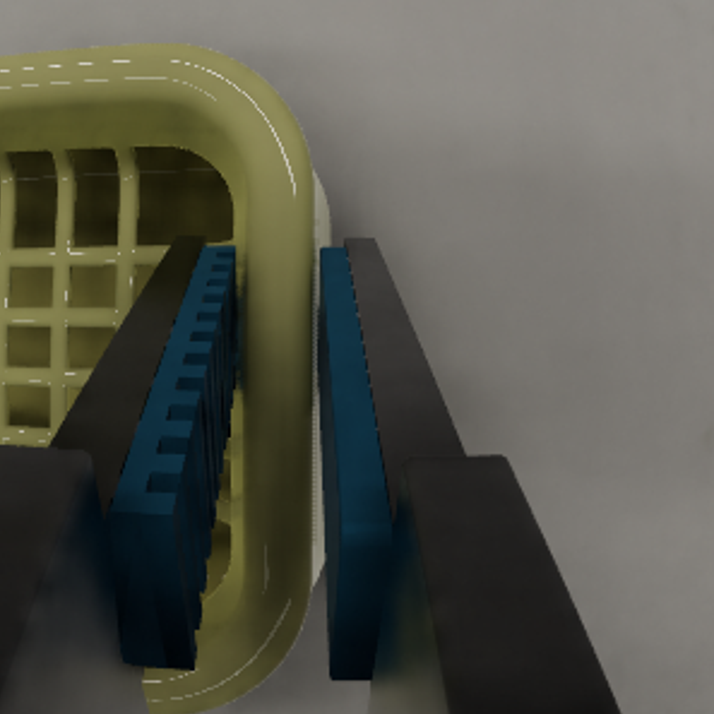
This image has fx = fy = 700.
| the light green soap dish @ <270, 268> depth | 3 in |
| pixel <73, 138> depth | 3 in |
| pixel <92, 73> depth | 3 in |
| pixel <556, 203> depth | 5 in |
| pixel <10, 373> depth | 4 in |
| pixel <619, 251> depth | 5 in |
